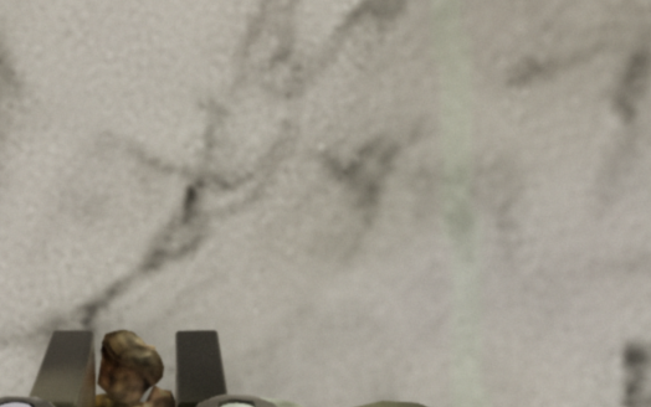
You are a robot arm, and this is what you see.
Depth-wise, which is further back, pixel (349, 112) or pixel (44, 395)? pixel (349, 112)
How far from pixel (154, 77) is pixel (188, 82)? roughly 7 mm
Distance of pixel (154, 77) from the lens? roughly 217 mm
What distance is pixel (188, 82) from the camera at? roughly 218 mm
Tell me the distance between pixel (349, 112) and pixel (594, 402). roughly 80 mm
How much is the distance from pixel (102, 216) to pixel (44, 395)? roughly 72 mm
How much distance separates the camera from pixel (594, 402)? roughly 242 mm
